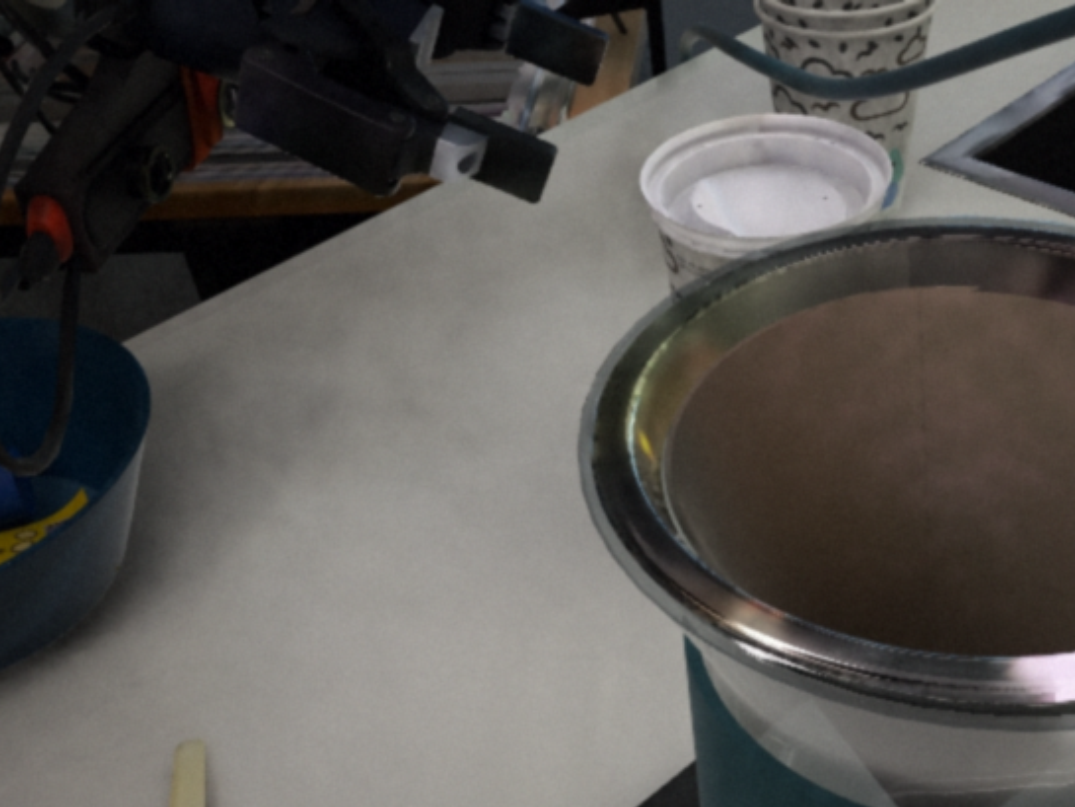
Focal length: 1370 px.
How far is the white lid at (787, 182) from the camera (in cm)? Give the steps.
Real size ≈ 9.3 cm
Edge pixels: (641, 182), (889, 182)
Size in the image = 889 − 641 = 248 px
Depth = focal length × real size / size in the image = 1370 × 9.3 / 248 = 51.4 cm
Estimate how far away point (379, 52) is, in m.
0.463
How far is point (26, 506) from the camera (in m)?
0.559
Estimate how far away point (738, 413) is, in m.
0.228
